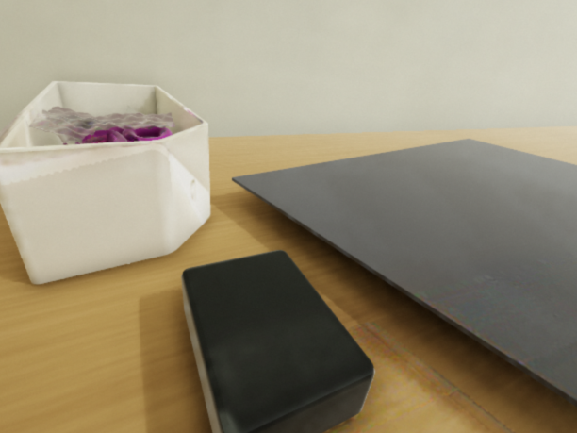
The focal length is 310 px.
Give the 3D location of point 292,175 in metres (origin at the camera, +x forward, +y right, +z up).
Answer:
(0.211, 0.003, 0.028)

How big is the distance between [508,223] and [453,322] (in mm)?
107

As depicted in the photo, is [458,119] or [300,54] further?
[458,119]

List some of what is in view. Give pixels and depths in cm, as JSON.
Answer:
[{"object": "crumpled translucent wrapper", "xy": [60, 125], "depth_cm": 15.1}, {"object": "small black case", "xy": [280, 347], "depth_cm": 8.6}, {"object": "dark grey rectangular slab", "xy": [496, 212], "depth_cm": 18.9}]

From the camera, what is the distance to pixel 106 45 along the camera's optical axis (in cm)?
27.6

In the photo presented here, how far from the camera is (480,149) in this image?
0.34 m

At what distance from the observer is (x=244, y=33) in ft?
1.06

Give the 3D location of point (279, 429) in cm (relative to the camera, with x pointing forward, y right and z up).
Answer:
(7.1, -0.2, -5.0)

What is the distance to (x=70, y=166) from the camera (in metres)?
0.11

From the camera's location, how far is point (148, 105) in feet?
0.89

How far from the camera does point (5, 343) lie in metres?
0.10

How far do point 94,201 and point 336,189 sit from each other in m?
0.13

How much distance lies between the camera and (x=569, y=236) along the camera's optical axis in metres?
0.17

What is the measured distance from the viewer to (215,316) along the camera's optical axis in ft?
0.30

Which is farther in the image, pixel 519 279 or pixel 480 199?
pixel 480 199

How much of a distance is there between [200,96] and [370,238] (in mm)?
270

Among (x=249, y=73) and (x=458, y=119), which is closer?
(x=249, y=73)

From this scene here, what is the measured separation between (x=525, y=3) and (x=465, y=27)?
136 mm
